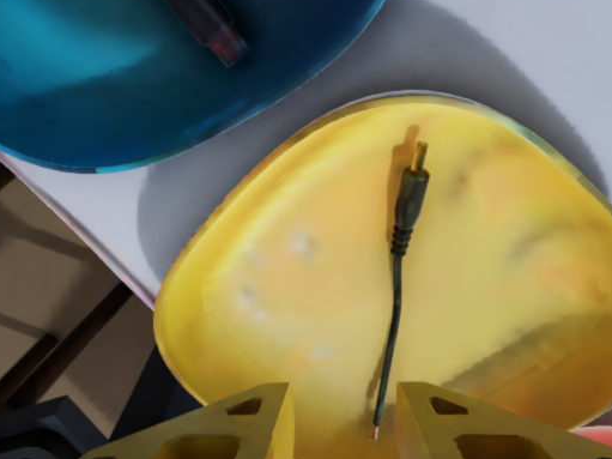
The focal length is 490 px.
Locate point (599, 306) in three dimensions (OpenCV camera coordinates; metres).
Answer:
(0.100, 0.026, 0.166)

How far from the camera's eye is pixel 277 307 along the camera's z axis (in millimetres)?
190

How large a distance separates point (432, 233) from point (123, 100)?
10.9cm

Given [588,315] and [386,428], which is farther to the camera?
[386,428]

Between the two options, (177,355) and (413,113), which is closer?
(413,113)

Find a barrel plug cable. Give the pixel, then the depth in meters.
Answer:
(408,207), 0.153 meters

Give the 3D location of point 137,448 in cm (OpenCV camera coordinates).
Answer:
(-2.3, 3.0, 6.9)

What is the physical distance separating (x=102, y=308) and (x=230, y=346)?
2.100ft

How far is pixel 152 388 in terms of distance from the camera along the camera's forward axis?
14.51 inches

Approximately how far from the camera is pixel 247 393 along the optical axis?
3.41 inches

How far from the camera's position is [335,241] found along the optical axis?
0.17 m

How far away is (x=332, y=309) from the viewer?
0.19 metres

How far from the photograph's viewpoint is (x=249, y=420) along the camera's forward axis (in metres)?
0.08

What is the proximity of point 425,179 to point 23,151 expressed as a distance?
11.5 centimetres

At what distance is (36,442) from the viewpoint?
0.770 feet

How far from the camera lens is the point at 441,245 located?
0.17m

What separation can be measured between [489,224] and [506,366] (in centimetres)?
6.2

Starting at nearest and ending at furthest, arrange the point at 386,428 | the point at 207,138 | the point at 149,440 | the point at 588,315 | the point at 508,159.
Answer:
1. the point at 149,440
2. the point at 207,138
3. the point at 508,159
4. the point at 588,315
5. the point at 386,428
